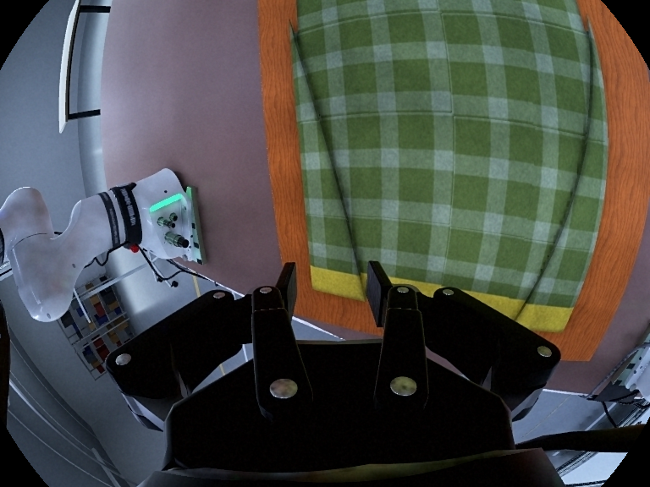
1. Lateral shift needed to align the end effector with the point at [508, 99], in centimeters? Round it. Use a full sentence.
The left/right gap between the gripper fingers and the point at [508, 99] measures 12cm right.
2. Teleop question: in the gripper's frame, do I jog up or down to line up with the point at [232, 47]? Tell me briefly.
Go up.
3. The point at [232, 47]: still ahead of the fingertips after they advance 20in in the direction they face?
No
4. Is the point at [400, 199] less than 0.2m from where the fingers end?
Yes
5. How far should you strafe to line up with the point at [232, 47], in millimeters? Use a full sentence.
The left-right offset of the point at [232, 47] with respect to the end effector is 156mm left.
